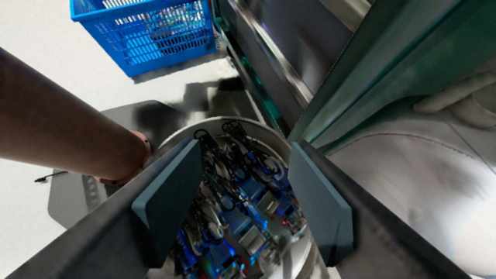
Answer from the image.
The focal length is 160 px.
<question>Left/right offset of pixel (479,218) with respect to the end effector in inches? A rough figure will do. Say it as you would aloud.</question>
<answer>Ten inches to the right</answer>
<question>Which sits nearest the claw tips: pixel (275,216) or the adapter near (256,187)?</question>
<answer>The adapter near (256,187)</answer>
<question>At what distance from the camera does pixel (470,22) appear in inches? A rough figure will do. Say it as you would aloud.</question>
<answer>Six inches</answer>
<question>Tell me which way, left or right, the TCP should go for pixel (470,22).</question>
<answer>Right</answer>
